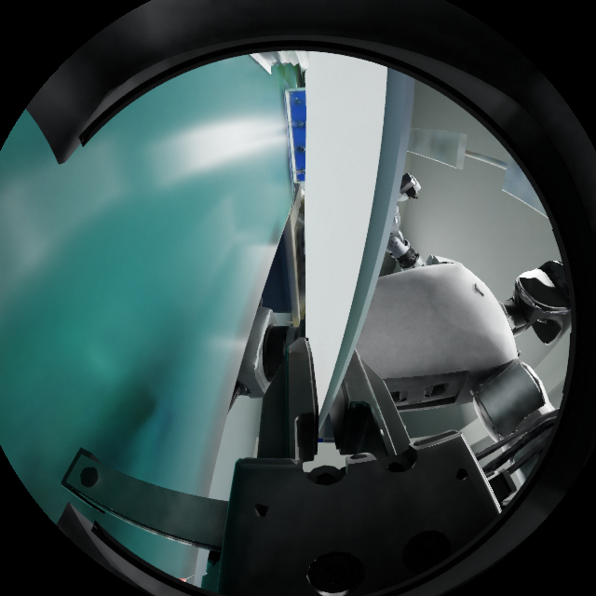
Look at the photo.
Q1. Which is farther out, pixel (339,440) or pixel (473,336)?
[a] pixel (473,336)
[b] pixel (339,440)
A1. [a] pixel (473,336)

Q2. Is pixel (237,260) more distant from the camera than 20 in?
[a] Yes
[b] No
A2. [b] No

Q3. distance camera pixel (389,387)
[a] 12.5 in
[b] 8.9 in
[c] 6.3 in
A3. [b] 8.9 in

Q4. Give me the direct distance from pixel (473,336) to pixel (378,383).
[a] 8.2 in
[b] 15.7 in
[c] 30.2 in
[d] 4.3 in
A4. [a] 8.2 in

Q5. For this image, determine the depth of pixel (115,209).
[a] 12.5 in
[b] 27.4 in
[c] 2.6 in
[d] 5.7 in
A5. [c] 2.6 in

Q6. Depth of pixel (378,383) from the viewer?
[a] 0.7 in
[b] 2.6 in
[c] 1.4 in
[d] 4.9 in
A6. [b] 2.6 in

